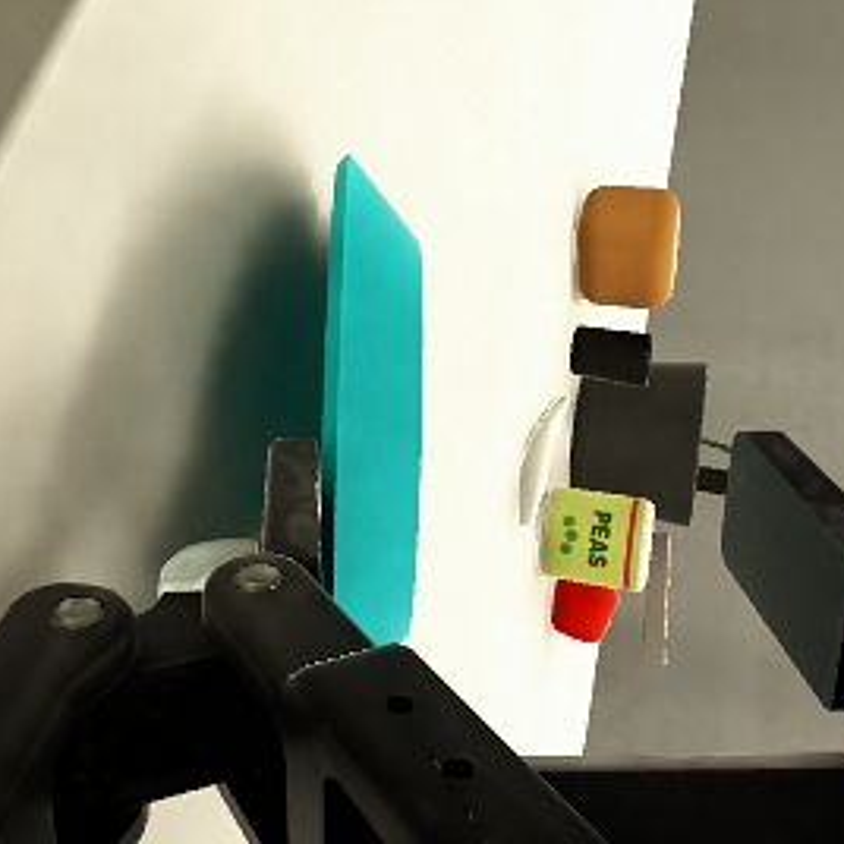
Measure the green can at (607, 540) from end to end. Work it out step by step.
Real span ~ 5.2 cm
Opposite edges: (542, 531), (651, 546)
Span in the image = sqrt((651 - 542)**2 + (546 - 531)**2) = 110 px
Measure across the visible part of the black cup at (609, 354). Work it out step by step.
Real span ~ 4.1 cm
Opposite edges: (570, 350), (651, 360)
Span in the image = sqrt((651 - 570)**2 + (360 - 350)**2) = 82 px
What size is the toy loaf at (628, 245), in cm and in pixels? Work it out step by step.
Real span ~ 6.3 cm
Opposite edges: (628, 186), (628, 307)
Span in the image = 307 - 186 = 121 px
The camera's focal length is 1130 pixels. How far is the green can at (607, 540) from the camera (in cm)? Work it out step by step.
Depth = focal length * real span / span in the image = 1130 * 5.2 / 110 = 53.4 cm
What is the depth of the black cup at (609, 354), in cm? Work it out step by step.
Depth = focal length * real span / span in the image = 1130 * 4.1 / 82 = 56.5 cm
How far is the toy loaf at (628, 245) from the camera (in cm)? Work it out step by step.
Depth = focal length * real span / span in the image = 1130 * 6.3 / 121 = 58.8 cm
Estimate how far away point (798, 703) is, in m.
1.567
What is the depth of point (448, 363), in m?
0.339
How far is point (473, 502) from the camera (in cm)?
39.8
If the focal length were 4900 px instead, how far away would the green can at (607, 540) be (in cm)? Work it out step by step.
Depth = focal length * real span / span in the image = 4900 * 5.2 / 110 = 231.6 cm
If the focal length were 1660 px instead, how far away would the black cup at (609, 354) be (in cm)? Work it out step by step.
Depth = focal length * real span / span in the image = 1660 * 4.1 / 82 = 83.0 cm
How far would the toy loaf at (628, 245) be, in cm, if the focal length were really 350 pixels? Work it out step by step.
Depth = focal length * real span / span in the image = 350 * 6.3 / 121 = 18.2 cm
